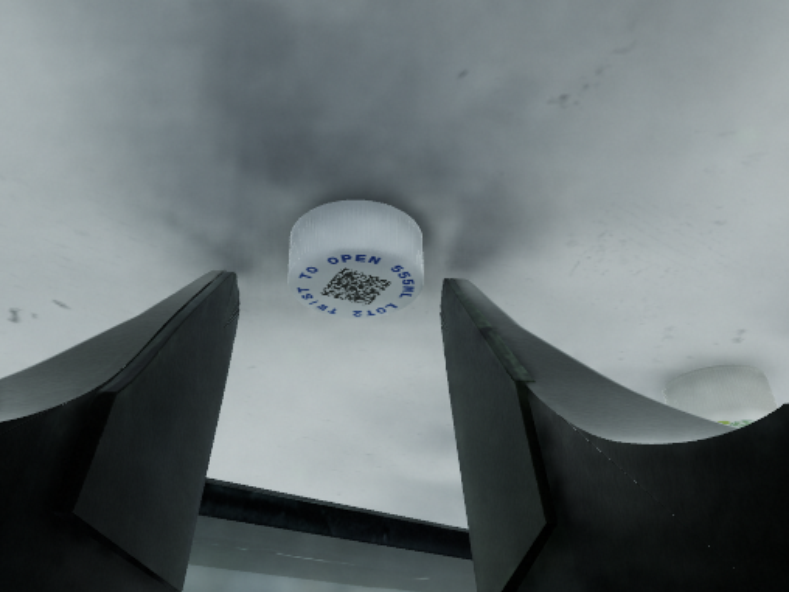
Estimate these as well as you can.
**What's the fingertip-to-target distance if the target is the surface at (x=420, y=75)? Answer in centimeters.**
5.2

**Quick one: depth of the surface at (x=496, y=58)? Answer in centimeters.**
10.5

**Is my end effector aligned on the surface at (x=496, y=58) inside 3.8cm?**
No

